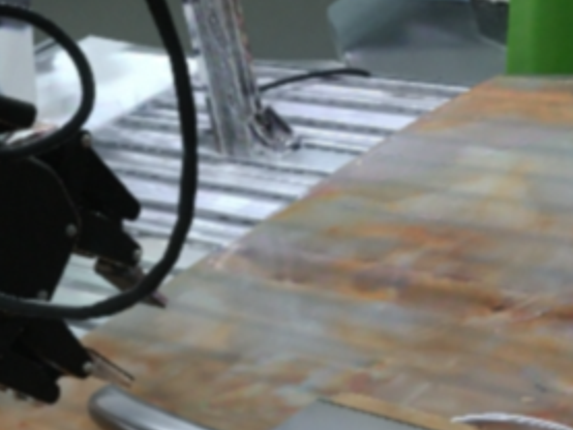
Input: Quick sanity check: the spot at pixel 48,323 more than 40 centimeters out from the camera? Write 1 for yes and 0 for no.
Output: 1
Input: Quick sanity check: the spot at pixel 52,77 more than 330 centimeters out from the camera? Write 1 for yes and 0 for no.
Output: 0
Input: Quick sanity check: the spot at pixel 54,127 more than 200 centimeters out from the camera? Write 1 for yes and 0 for no.
Output: 0
Input: Quick sanity check: the spot at pixel 143,85 more than 250 centimeters out from the camera? Write 1 for yes and 0 for no.
Output: 0
